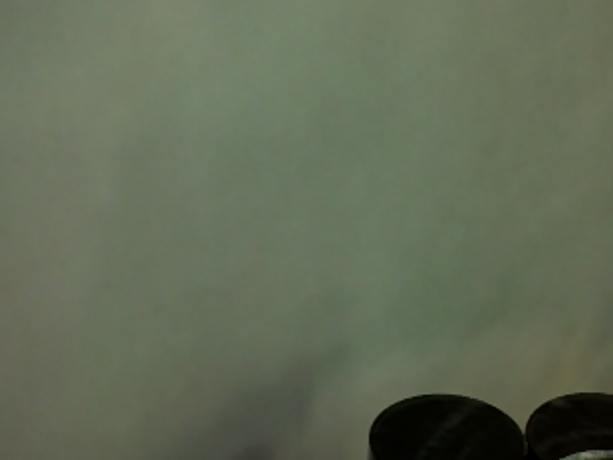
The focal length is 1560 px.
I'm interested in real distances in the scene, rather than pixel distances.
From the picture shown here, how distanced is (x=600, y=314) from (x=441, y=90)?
0.560 feet

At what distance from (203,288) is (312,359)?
6.3 centimetres

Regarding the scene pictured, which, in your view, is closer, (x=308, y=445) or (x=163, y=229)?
(x=163, y=229)

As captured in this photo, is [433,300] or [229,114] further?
[433,300]

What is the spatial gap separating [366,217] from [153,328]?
8.8cm

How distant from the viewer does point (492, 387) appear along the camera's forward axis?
57.6 centimetres

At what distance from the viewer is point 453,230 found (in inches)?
20.53

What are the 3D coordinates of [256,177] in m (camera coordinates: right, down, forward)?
(-0.014, -0.015, 0.437)

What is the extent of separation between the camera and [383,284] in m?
0.50

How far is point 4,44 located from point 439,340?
0.750 ft

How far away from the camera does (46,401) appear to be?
40.4 cm

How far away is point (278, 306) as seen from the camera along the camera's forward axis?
46.4 cm

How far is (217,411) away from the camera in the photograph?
458 millimetres

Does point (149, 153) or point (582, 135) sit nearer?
point (149, 153)

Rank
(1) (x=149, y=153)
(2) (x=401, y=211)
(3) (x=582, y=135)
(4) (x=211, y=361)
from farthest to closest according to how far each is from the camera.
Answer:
(3) (x=582, y=135) → (2) (x=401, y=211) → (4) (x=211, y=361) → (1) (x=149, y=153)

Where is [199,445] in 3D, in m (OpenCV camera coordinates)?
(-0.031, 0.063, 0.457)

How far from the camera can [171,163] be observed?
1.344 feet

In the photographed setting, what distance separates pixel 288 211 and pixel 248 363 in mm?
48

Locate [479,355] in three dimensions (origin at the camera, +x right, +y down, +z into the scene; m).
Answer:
(0.062, 0.045, 0.561)

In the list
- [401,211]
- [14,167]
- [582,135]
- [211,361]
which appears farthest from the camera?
[582,135]

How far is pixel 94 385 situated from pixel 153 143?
0.07 meters

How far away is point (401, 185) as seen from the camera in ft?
1.61

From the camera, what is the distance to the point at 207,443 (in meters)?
0.46
